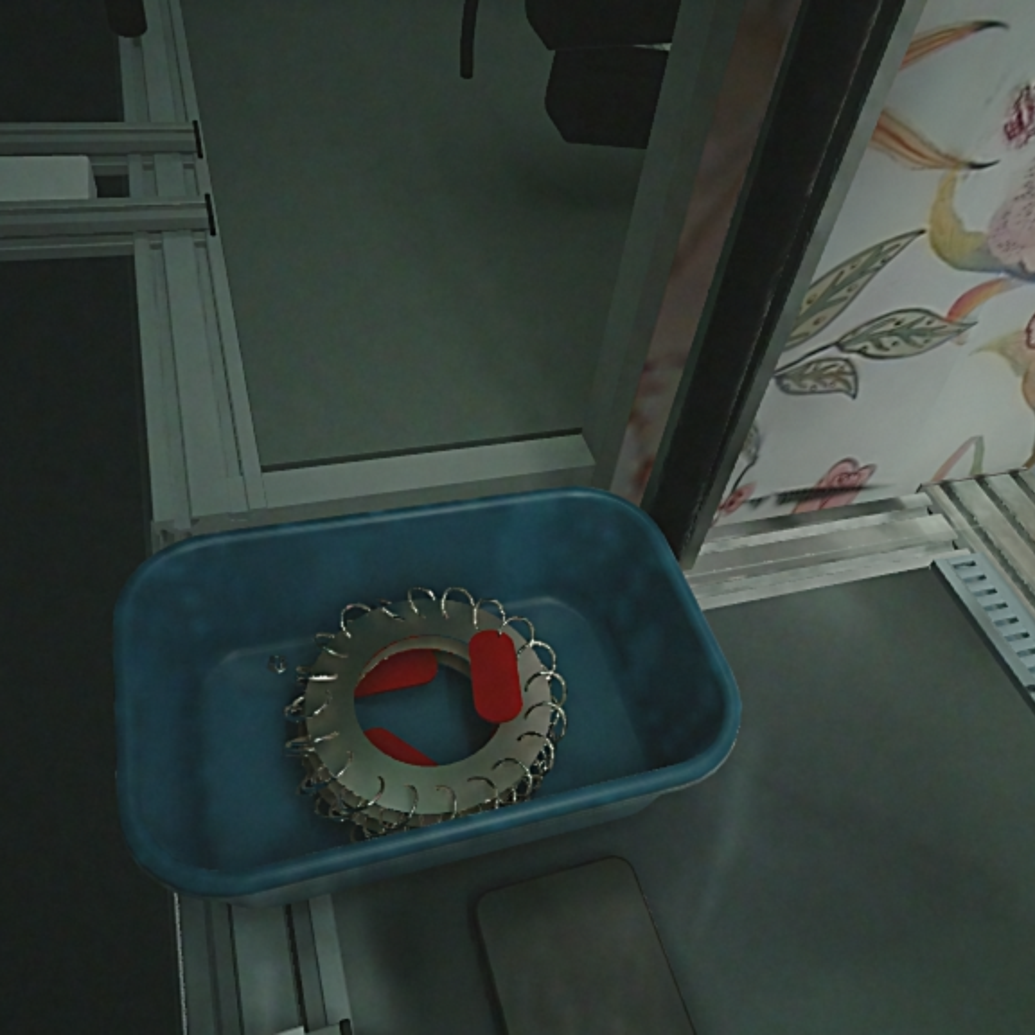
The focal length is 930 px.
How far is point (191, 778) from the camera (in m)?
0.402
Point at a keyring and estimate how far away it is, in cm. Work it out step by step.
Pixel: (495, 665)
Opposite edges: (307, 733), (556, 672)
Apparent span = √((556 − 307)² + (733 − 672)²) = 256 px
Physical span ≈ 11.7 cm
Depth = focal length × physical span / apparent span = 930 × 11.7 / 256 = 42.5 cm
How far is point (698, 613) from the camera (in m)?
0.425
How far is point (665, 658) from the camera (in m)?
0.442
